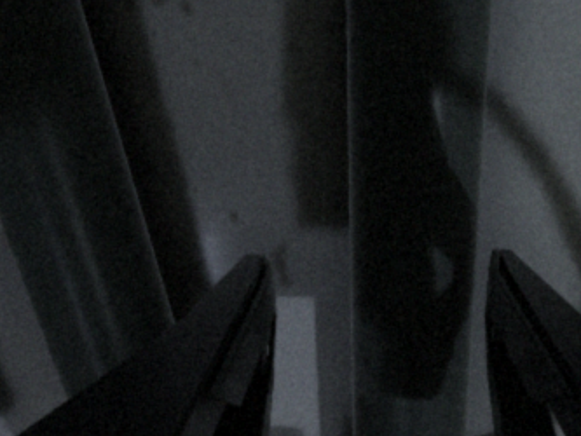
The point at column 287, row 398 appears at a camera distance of 0.208 metres.
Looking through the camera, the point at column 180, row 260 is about 0.194 metres away.
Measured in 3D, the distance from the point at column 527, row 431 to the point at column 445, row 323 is 0.031 metres.
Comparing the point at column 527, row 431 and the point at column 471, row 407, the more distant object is the point at column 471, row 407.
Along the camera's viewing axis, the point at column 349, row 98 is 0.157 metres out.
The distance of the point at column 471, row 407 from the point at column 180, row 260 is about 0.080 metres.
